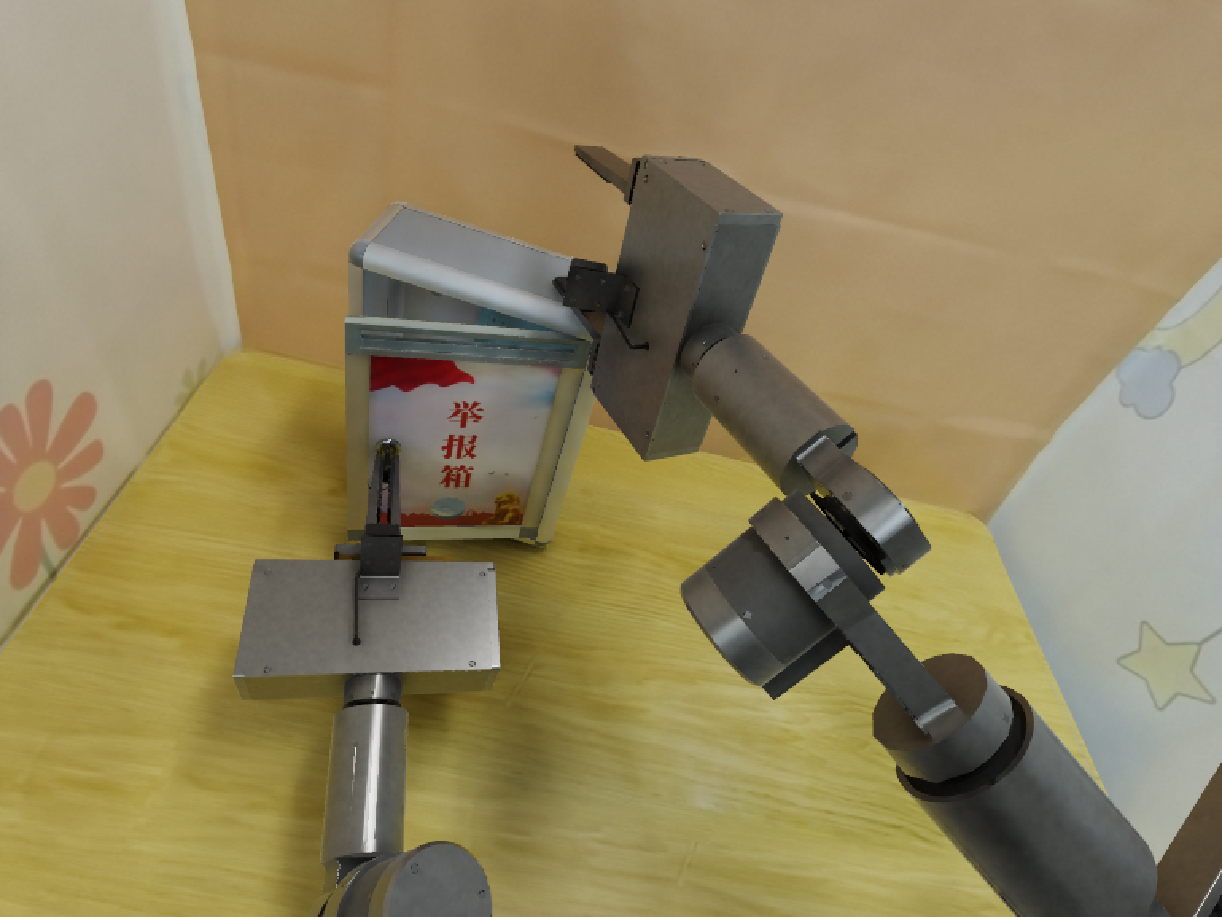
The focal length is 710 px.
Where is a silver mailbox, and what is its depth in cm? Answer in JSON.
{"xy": [412, 386], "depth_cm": 55.0}
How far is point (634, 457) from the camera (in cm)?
87.1
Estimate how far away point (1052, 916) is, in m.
0.317
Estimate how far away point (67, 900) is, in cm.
44.8
